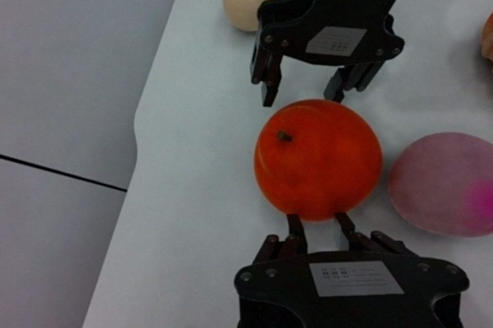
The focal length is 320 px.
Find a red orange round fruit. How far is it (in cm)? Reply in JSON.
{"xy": [322, 147], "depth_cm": 18.0}
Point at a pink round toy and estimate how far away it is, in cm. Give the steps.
Location: (446, 192)
Opposite edges: (444, 235), (464, 133)
Size in the image = sqrt((464 - 444)^2 + (235 - 133)^2) = 104 px
Physical size: about 5.9 cm
Depth = focal length * physical size / size in the image = 320 * 5.9 / 104 = 18.2 cm
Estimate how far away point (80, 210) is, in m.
0.294
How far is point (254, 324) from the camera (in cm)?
12.3
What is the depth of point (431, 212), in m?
0.173
